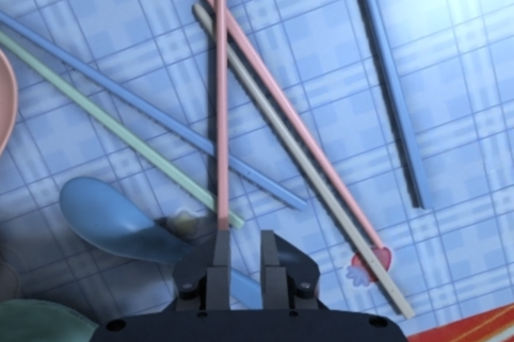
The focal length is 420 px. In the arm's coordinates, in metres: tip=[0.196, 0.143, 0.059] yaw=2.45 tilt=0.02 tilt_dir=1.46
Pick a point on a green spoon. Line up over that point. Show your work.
Green spoon: at (13, 325)
Spot straight below the gripper: (243, 215)
Error right in the picture ≈ -0.144 m
Error up in the picture ≈ -0.069 m
Picture right, in the arm's axes = (cos(yaw), sin(yaw)) = (cos(2.45), sin(2.45)) = (-0.770, 0.638)
Picture up, in the arm's axes = (-sin(yaw), cos(yaw)) = (-0.638, -0.770)
Move = error right × picture right + error up × picture up = -0.144 × (-0.770, 0.638) + (-0.069) × (-0.638, -0.770) = (0.155, -0.039) m
New position = tip + move = (0.196, 0.143) + (0.155, -0.039) = (0.351, 0.104) m
Length of the move = √(0.155² + (-0.039)²) = 0.160 m
Lined up before the move (within 0.02 m)? 0.160 ≥ 0.02, so no
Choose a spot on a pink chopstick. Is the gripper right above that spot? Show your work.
Pink chopstick: at (224, 175)
Spot straight below the gripper: (243, 215)
Error right in the picture ≈ -0.011 m
Error up in the picture ≈ 0.029 m
Picture right, in the arm's axes = (cos(yaw), sin(yaw)) = (cos(2.45), sin(2.45)) = (-0.770, 0.638)
Picture up, in the arm's axes = (-sin(yaw), cos(yaw)) = (-0.638, -0.770)
Move = error right × picture right + error up × picture up = -0.011 × (-0.770, 0.638) + 0.029 × (-0.638, -0.770) = (-0.010, -0.029) m
New position = tip + move = (0.196, 0.143) + (-0.010, -0.029) = (0.186, 0.114) m
Length of the move = √((-0.010)² + (-0.029)²) = 0.031 m
Lined up (within 0.02 m)? 0.031 ≥ 0.02, so no
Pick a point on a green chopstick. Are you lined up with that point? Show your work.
Green chopstick: at (141, 147)
Spot straight below the gripper: (243, 215)
Error right in the picture ≈ -0.058 m
Error up in the picture ≈ 0.044 m
Picture right, in the arm's axes = (cos(yaw), sin(yaw)) = (cos(2.45), sin(2.45)) = (-0.770, 0.638)
Picture up, in the arm's axes = (-sin(yaw), cos(yaw)) = (-0.638, -0.770)
Move = error right × picture right + error up × picture up = -0.058 × (-0.770, 0.638) + 0.044 × (-0.638, -0.770) = (0.017, -0.071) m
New position = tip + move = (0.196, 0.143) + (0.017, -0.071) = (0.213, 0.072) m
Length of the move = √(0.017² + (-0.071)²) = 0.073 m
Lined up (within 0.02 m)? 0.073 ≥ 0.02, so no
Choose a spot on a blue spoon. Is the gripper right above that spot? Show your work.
Blue spoon: at (127, 237)
Spot straight below the gripper: (243, 215)
Error right in the picture ≈ -0.066 m
Error up in the picture ≈ -0.004 m
Picture right, in the arm's axes = (cos(yaw), sin(yaw)) = (cos(2.45), sin(2.45)) = (-0.770, 0.638)
Picture up, in the arm's axes = (-sin(yaw), cos(yaw)) = (-0.638, -0.770)
Move = error right × picture right + error up × picture up = -0.066 × (-0.770, 0.638) + (-0.004) × (-0.638, -0.770) = (0.053, -0.039) m
New position = tip + move = (0.196, 0.143) + (0.053, -0.039) = (0.249, 0.104) m
Length of the move = √(0.053² + (-0.039)²) = 0.066 m
Lined up (within 0.02 m)? 0.066 ≥ 0.02, so no
